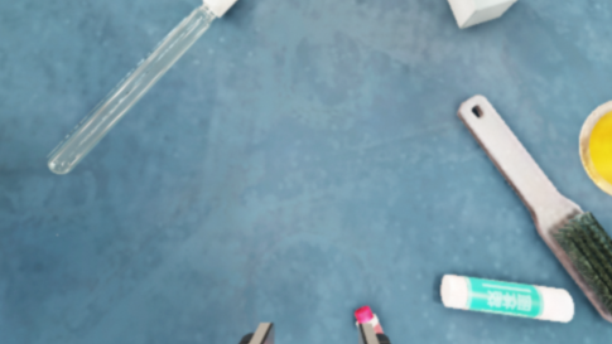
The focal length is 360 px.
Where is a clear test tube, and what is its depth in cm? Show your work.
Pixel: (138, 86)
Edges: (51, 171), (210, 6)
Span in pixels = sqrt((210 - 51)**2 + (171 - 6)**2) = 229 px
True span ~ 18.3 cm
Distance = focal length * true span / span in pixels = 360 * 18.3 / 229 = 28.8 cm
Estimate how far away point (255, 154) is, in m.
0.303
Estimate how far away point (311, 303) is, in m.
0.291
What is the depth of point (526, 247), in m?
0.296
